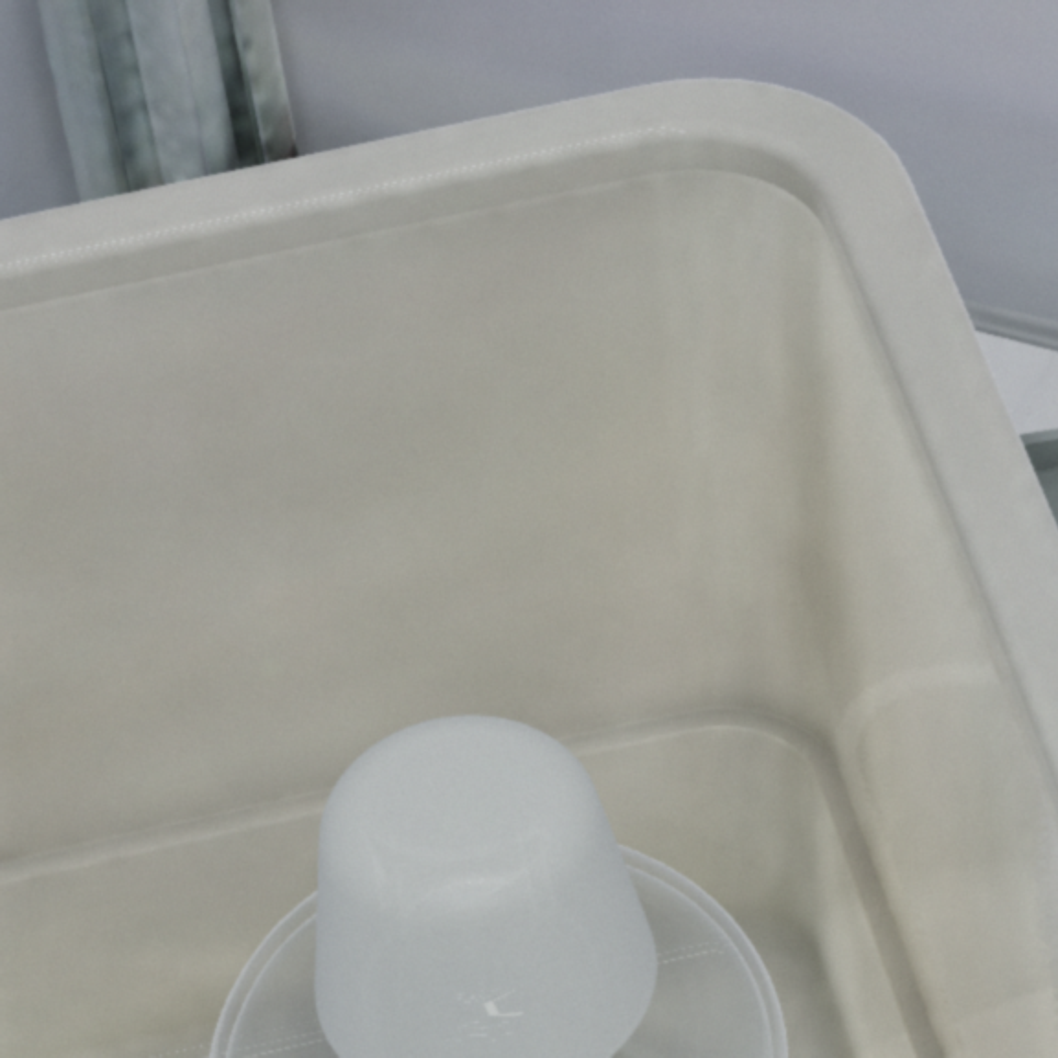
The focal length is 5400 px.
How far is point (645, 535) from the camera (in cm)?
75.0
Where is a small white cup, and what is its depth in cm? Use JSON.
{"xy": [423, 891], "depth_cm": 67.8}
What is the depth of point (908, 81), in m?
0.924
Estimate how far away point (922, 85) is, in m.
0.923
